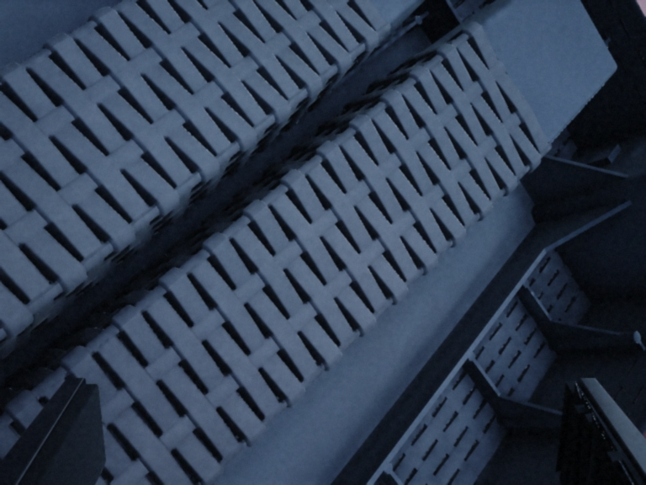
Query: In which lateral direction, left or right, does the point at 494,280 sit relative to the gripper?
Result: Right, I think.
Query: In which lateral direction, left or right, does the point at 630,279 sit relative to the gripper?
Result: Right, I think.
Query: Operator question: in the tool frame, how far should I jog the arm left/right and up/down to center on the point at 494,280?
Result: To line the gripper up with the point at 494,280 in its own frame, it should move 0.087 meters right and 0.054 meters down.
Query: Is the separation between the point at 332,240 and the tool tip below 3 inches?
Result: No.
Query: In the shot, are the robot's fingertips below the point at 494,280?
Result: Yes.
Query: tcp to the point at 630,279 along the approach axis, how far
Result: 0.236 meters forward.
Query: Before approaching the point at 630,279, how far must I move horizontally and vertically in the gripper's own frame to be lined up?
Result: Move the gripper 0.162 meters right and 0.058 meters down.
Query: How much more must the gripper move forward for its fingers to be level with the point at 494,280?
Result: It's 0.224 meters.
